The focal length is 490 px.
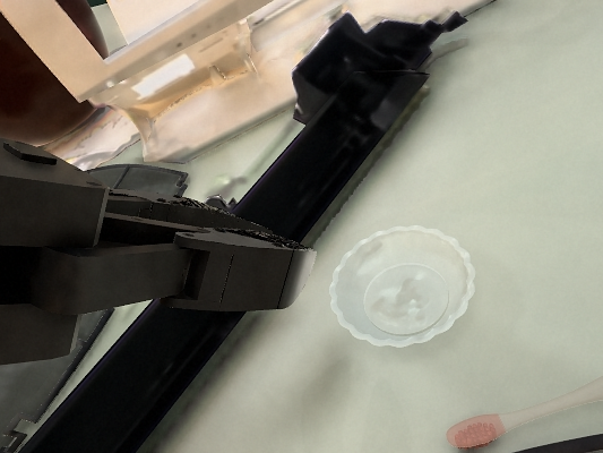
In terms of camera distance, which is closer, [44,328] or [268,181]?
[44,328]

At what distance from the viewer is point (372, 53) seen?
16.88 inches

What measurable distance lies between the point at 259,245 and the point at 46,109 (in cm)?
53.5

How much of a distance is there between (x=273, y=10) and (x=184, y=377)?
0.419m

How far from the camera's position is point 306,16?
0.586 meters

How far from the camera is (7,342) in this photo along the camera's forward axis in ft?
0.444

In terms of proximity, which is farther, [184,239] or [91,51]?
[91,51]

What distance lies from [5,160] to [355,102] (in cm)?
30.6

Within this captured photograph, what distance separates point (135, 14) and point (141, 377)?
47.6 cm

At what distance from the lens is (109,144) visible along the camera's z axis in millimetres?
601

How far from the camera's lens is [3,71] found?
0.557 meters

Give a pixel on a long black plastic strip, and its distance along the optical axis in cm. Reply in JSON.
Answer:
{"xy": [370, 69], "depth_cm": 42.4}

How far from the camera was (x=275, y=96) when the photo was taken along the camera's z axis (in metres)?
0.526

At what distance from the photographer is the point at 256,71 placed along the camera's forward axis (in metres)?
0.571

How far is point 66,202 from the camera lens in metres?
0.135

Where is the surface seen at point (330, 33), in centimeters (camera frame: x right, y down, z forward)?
(2.5, -16.3, 41.8)

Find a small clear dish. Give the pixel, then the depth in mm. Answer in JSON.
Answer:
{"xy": [410, 280], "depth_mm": 312}

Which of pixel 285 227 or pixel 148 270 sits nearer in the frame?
pixel 148 270

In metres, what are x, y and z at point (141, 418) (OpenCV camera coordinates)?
(-0.097, 0.116, 0.297)
